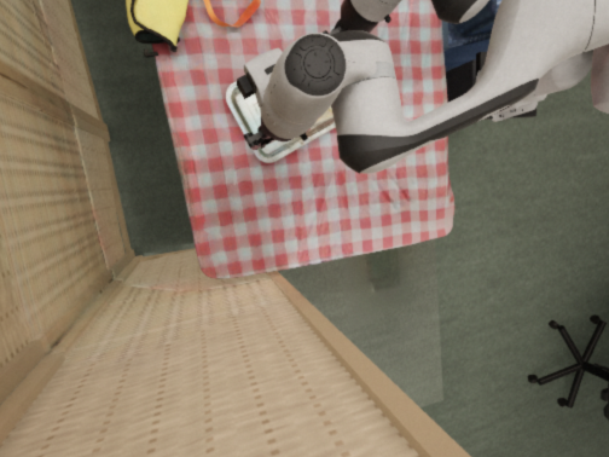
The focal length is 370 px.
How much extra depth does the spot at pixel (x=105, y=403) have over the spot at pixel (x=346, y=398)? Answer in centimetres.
about 7.0 cm
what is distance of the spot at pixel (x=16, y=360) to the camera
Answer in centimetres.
about 55.0 cm
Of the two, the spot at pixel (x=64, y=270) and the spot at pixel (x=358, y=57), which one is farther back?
the spot at pixel (x=64, y=270)
